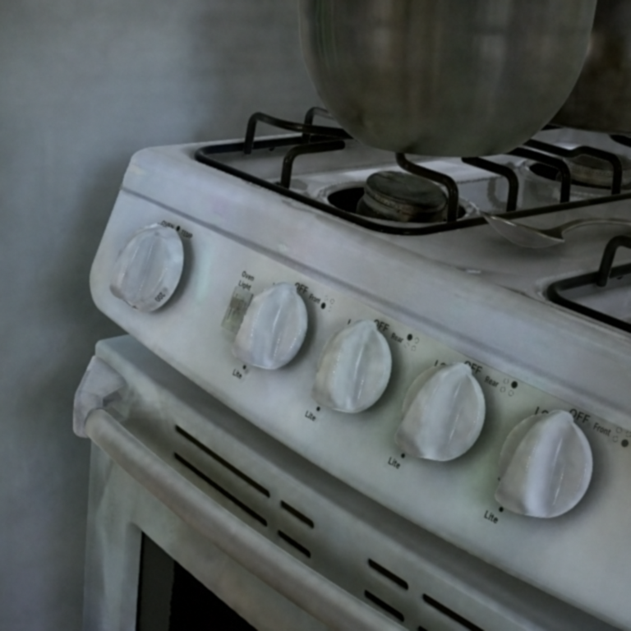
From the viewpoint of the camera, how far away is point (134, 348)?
0.94 m

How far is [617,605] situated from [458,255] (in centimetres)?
23.1

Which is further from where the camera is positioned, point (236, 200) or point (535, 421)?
point (236, 200)

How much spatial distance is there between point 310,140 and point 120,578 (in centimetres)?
37.0

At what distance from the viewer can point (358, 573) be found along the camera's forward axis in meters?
0.73

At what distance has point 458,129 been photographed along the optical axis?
80.8 centimetres

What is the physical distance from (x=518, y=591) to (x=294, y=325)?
0.659ft

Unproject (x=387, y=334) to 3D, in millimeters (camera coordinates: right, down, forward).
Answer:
(41, 11, 719)

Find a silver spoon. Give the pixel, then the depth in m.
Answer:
(542, 238), 0.742 m

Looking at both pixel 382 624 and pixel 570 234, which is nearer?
pixel 382 624

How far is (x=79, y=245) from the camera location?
3.371 feet

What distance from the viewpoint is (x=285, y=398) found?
2.505ft

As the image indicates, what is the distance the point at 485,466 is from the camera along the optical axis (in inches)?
25.90

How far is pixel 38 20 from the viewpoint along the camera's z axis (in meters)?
0.93

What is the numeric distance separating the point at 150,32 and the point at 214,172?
19.1 cm

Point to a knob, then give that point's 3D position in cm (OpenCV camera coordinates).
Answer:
[154, 273], at (-10.7, -2.8, 83.8)

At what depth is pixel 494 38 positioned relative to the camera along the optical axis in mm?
773

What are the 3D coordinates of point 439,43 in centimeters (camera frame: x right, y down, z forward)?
(7.6, -16.6, 77.3)

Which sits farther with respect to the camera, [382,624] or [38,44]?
[38,44]
